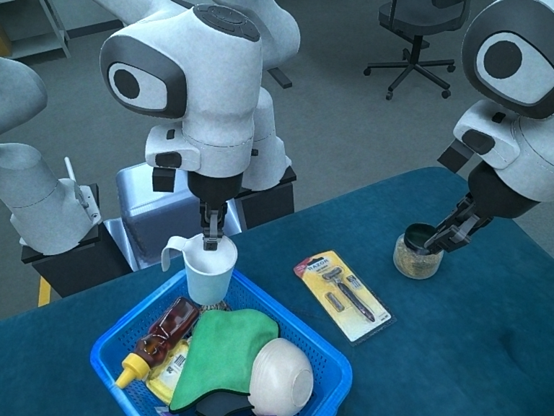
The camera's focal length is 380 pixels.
Of the green cloth at (217, 376) and the cup at (213, 264), the camera is farther from the cup.
Measured from the camera, the clear jar at (407, 263) is 73cm away.
A string stretched from the cup at (213, 264) to point (185, 383) would measure 19cm.
